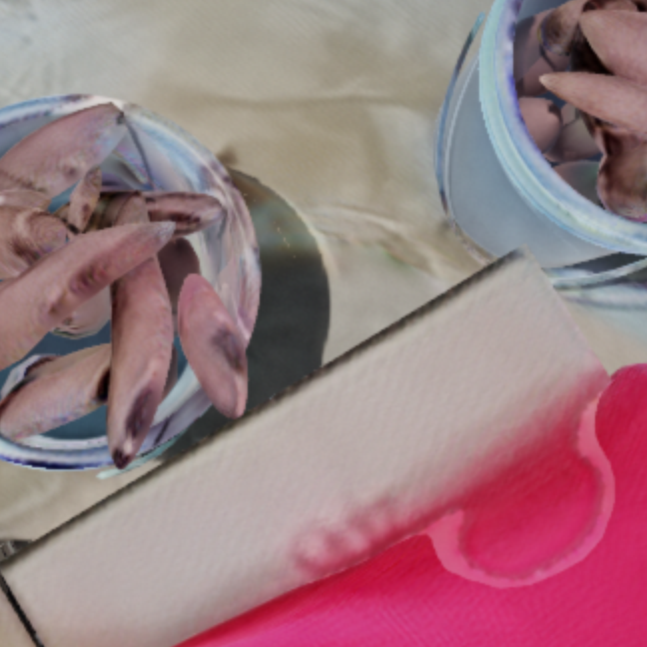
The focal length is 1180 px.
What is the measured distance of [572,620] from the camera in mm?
579

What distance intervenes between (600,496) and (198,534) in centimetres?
20.3

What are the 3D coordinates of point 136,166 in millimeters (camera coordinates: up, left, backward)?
(99, 118, -737)

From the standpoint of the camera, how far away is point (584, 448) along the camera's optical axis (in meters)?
0.602

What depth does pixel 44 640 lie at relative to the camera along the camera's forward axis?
52.2 centimetres

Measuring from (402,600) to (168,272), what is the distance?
10.08 inches

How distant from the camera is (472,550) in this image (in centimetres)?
57.9

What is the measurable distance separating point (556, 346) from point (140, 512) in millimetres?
226

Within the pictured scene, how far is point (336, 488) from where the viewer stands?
1.863 feet

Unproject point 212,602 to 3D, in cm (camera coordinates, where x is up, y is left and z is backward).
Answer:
(-13.0, 5.2, -54.4)

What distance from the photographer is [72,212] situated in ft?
2.053

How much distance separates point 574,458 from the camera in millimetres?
600

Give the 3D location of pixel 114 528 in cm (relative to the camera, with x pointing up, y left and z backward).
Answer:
(-9.5, 9.7, -53.8)

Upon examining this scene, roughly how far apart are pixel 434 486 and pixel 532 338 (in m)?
0.092

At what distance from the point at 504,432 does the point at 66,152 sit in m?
0.281

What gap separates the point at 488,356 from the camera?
1.964 feet

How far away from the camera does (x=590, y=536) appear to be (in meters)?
0.595

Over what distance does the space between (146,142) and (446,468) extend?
0.265 metres
